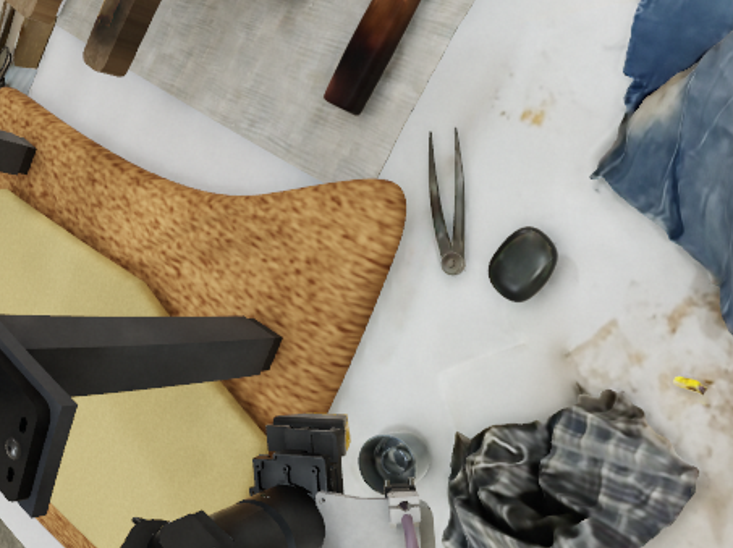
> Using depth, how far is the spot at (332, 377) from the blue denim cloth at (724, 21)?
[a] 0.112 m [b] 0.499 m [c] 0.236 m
b
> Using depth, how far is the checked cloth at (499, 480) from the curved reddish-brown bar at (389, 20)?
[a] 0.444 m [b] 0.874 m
a
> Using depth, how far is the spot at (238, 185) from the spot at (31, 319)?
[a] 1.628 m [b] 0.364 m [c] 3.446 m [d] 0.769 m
b
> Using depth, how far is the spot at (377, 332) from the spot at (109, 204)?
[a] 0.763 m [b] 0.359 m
b
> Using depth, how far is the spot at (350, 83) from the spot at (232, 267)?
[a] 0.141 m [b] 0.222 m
b
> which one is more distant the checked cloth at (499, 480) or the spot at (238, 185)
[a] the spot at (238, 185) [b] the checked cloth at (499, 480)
a
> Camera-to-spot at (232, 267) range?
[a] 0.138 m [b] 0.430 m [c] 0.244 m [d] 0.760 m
d
